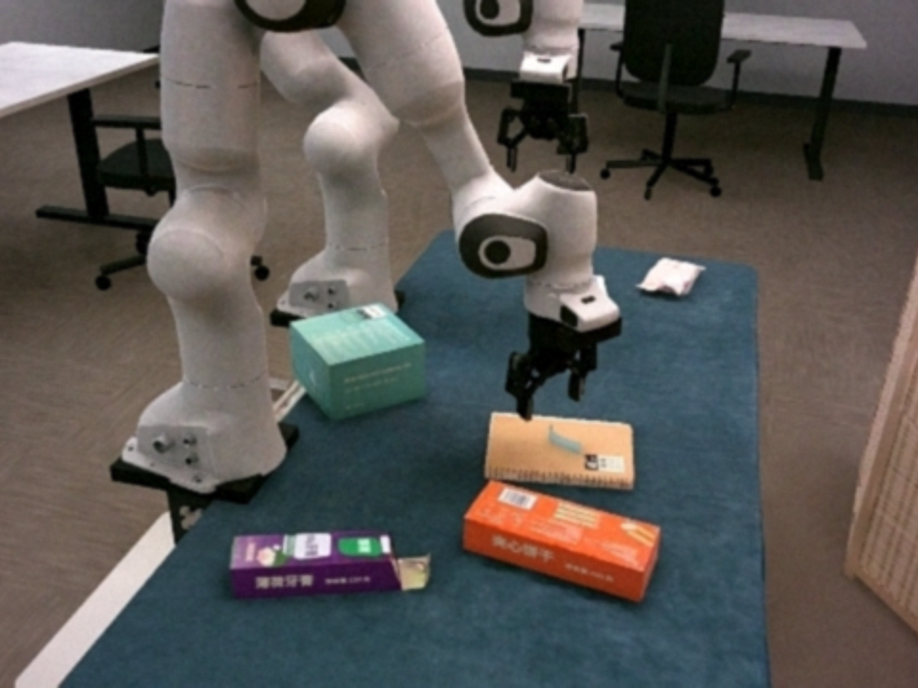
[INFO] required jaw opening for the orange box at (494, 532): 0.1 m
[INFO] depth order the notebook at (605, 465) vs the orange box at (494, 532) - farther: the notebook
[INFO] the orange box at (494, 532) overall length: 0.2 m
